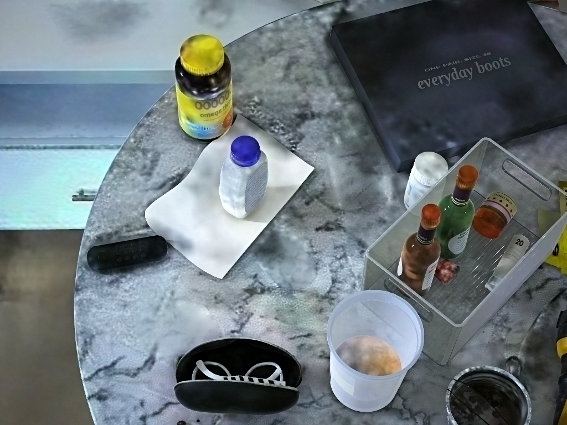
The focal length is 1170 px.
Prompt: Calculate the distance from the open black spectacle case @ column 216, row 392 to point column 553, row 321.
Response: 1.5 feet

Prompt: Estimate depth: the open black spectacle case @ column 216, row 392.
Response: 4.6 feet

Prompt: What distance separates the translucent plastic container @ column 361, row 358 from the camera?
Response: 4.8 feet

